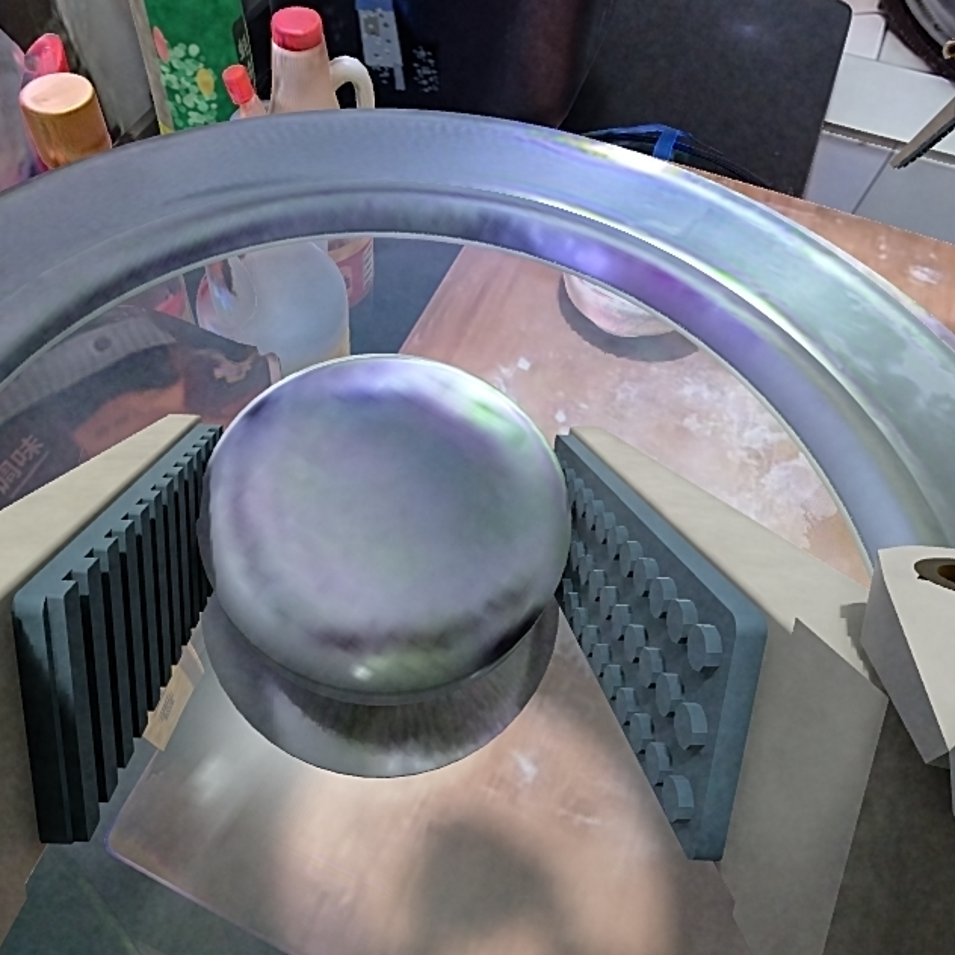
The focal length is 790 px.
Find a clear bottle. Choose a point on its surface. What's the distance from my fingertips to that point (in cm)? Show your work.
Where the fingertips would meet: at (383, 497), depth ≈ 10.4 cm
Clear bottle: at (295, 79), depth ≈ 44.2 cm
Ahead = object depth − fingertip depth = 44.2 − 10.4 = 33.8 cm
Right of the fingertips ≈ -4.6 cm
Down from the fingertips ≈ -24.0 cm
Straight-line distance = √(ahead² + right² + down²) = √(33.8² + (-4.6)² + (-24.0)²) = 41.7 cm
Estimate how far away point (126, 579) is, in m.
0.063
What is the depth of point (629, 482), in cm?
7.7
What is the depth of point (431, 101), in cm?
67.8
